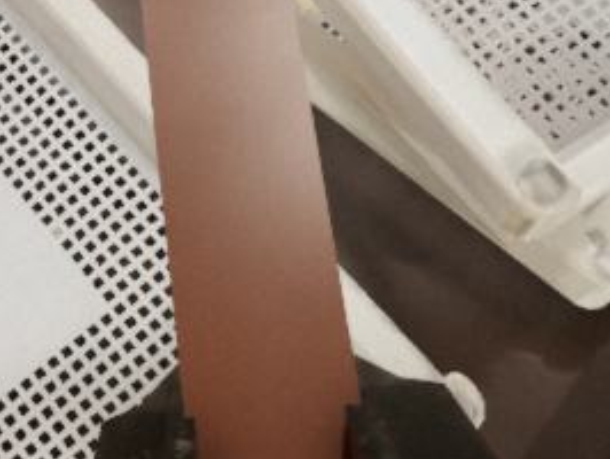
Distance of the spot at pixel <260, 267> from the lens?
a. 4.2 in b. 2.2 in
a
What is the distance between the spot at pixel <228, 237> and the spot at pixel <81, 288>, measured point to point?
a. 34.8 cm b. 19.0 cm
a
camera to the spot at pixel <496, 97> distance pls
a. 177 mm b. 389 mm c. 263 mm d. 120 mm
b
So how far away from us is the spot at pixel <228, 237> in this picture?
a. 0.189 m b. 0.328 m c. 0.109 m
c
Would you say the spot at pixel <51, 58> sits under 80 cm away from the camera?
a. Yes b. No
a
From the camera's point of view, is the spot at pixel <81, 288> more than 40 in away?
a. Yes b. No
b
